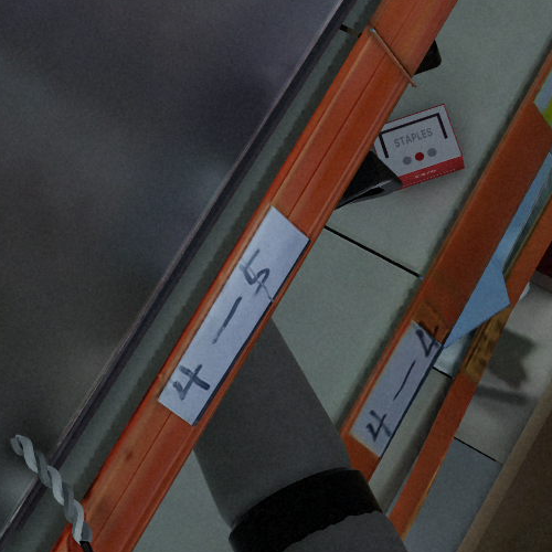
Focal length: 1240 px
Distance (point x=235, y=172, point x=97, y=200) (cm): 5.1
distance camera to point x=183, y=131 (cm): 44.6
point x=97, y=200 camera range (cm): 44.6
